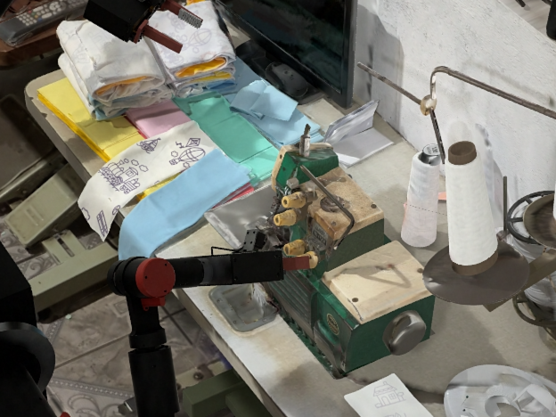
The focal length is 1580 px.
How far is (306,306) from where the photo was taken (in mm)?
2432

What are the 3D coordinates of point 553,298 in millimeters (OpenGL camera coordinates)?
(419, -137, -2407)

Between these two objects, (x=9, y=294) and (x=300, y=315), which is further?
(x=300, y=315)

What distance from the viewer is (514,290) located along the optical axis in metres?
2.08

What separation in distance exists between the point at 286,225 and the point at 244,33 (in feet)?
2.17

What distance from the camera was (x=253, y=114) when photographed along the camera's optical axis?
9.417 feet

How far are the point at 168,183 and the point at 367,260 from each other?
0.46m

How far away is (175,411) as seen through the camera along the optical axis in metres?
2.17

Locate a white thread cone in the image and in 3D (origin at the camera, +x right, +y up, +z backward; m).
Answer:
(470, 251), at (0.251, -0.056, -2.071)

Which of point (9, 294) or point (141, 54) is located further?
point (141, 54)

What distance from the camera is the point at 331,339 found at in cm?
240.9

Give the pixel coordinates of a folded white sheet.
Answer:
[345,146]

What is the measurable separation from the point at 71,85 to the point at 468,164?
112.9cm

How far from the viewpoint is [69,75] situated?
2910mm

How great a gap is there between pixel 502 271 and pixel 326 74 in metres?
0.83

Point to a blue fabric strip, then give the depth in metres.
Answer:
[206,192], 2.704 metres

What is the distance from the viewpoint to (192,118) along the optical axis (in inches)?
113.09

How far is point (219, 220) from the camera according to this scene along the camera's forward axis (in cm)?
252.6

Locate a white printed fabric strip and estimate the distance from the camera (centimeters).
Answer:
(137, 164), 276.4 centimeters

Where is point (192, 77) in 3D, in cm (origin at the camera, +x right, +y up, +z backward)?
(-15.5, 23.8, -289.4)

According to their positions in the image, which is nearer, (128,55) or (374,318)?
(374,318)
